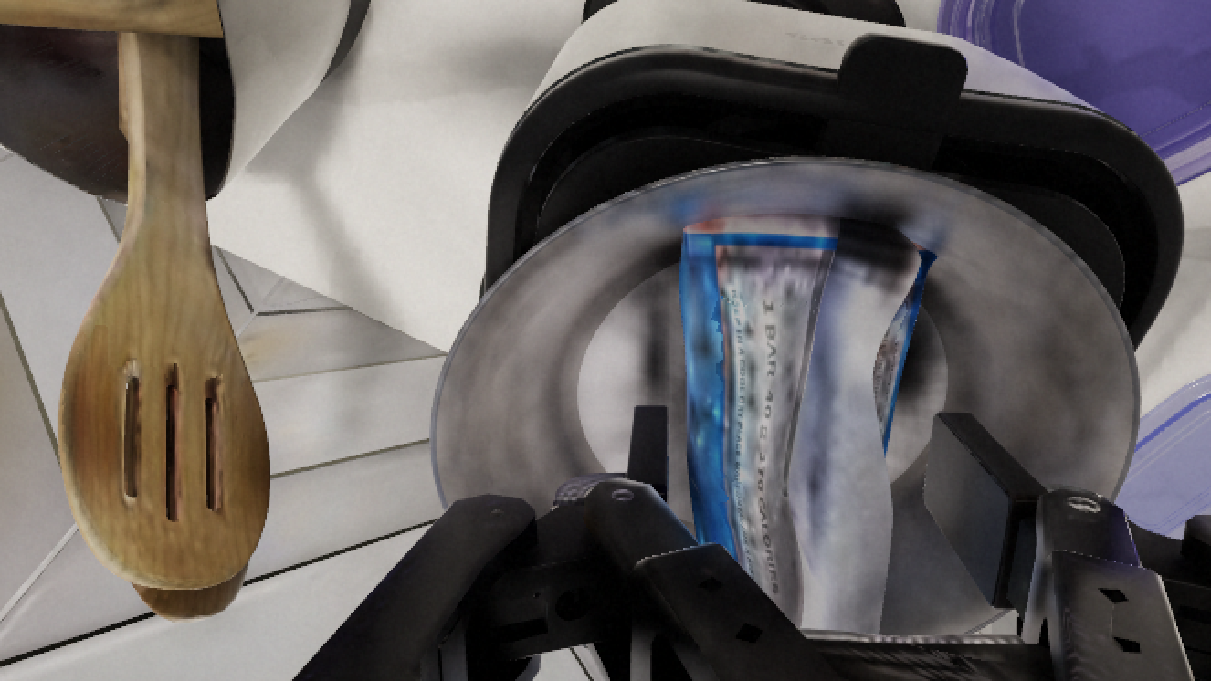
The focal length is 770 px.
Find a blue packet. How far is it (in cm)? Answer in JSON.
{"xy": [822, 515], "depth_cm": 14.2}
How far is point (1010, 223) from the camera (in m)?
0.12
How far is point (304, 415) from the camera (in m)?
0.39
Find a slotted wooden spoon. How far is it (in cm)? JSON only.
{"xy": [167, 274], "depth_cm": 24.1}
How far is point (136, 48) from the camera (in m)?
0.28
